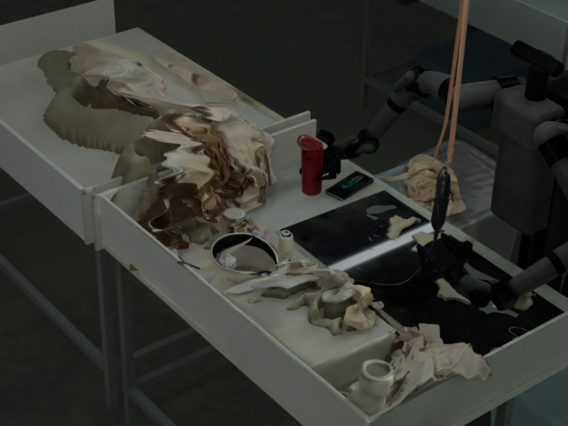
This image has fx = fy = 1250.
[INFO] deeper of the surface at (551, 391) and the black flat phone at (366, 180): the black flat phone at (366, 180)
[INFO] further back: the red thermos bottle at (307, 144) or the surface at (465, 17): the red thermos bottle at (307, 144)
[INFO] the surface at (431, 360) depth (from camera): 10 feet
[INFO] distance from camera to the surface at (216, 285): 11 feet
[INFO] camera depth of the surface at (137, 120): 14 feet
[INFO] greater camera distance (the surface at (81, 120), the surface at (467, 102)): the surface at (81, 120)
